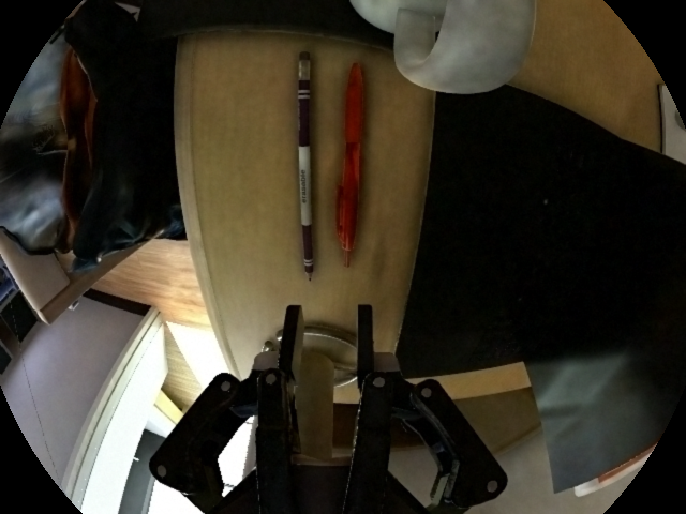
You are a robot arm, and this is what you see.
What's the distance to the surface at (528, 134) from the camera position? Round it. around 6 in
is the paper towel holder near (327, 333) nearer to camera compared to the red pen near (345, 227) no
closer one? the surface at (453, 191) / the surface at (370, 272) the surface at (453, 191)
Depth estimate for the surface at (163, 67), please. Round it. around 6 in
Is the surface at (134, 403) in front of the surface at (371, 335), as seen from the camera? no
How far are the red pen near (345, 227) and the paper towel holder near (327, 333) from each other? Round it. around 5 in
